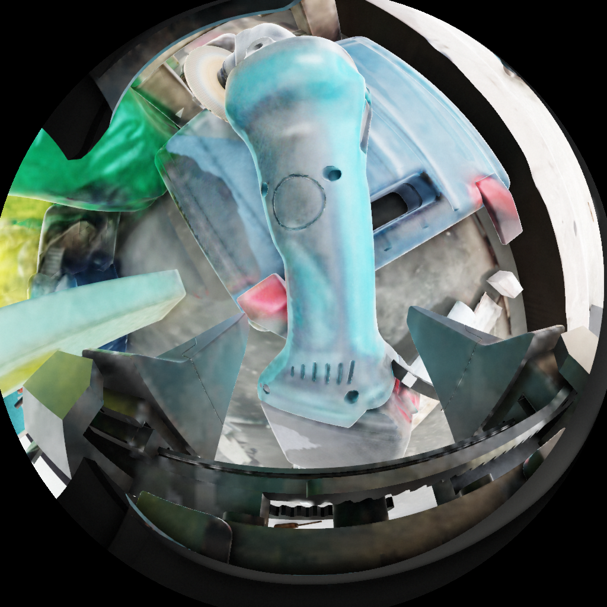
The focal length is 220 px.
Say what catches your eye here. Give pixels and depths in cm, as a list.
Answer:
- teal cordless angle grinder (288,103): 7.3 cm

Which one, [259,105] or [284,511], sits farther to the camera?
[259,105]

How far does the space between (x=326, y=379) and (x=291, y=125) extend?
139mm

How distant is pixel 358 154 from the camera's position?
8.8cm

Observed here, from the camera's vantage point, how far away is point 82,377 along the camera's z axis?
0.091ft

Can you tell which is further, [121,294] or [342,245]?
[121,294]

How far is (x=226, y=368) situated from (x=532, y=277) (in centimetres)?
33.3

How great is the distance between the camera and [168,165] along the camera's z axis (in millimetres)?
158

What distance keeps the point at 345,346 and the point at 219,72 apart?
0.214 metres

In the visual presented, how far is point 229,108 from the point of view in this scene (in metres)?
0.079

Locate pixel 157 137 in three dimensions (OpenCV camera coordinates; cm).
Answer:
(-17.5, -19.9, 16.4)

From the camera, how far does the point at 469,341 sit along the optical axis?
0.202 ft

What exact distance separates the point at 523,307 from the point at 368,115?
12.51 inches

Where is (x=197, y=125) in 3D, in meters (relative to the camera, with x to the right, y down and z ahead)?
(-0.104, -0.176, 0.145)

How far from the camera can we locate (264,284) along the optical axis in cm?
12.7

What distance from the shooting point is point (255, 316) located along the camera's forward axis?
0.132 meters

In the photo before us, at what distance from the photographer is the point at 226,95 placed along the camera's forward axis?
0.076 meters

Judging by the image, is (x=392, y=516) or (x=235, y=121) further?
(x=392, y=516)
